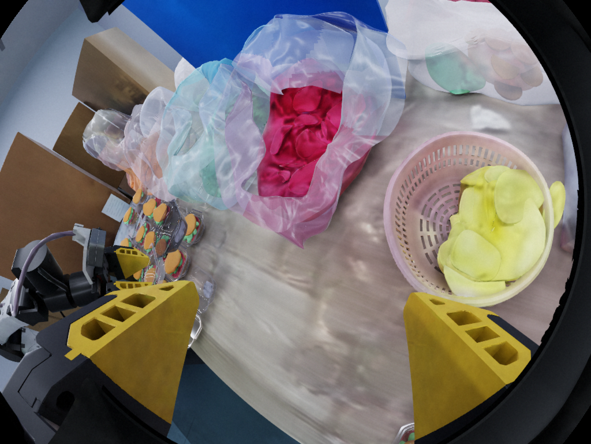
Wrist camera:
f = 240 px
Compute the depth difference, the pink plastic basket at 414,236 minus the yellow slice at 481,258. (Unit: cm) Leave out the unit.
8.6

Compared with the clear box at 174,232, is the spot at pixel 491,174 closer to the camera? Answer yes or no.
Yes.

Calculate the distance from the clear box at 174,232 to the pink plastic basket at 414,236. (Unit: cm) Leave out the unit.
36.0

Answer this for the image: the yellow foam slices at 509,196 closer to the camera than the spot at pixel 292,187? Answer yes or no.
Yes.

How far is the spot at pixel 152,415 from where the picture was taken (cm)? Leave out the unit.
5.5

Which is farther from the spot the photo was taken from, the spot at pixel 116,235 or the spot at pixel 438,295?
spot at pixel 116,235

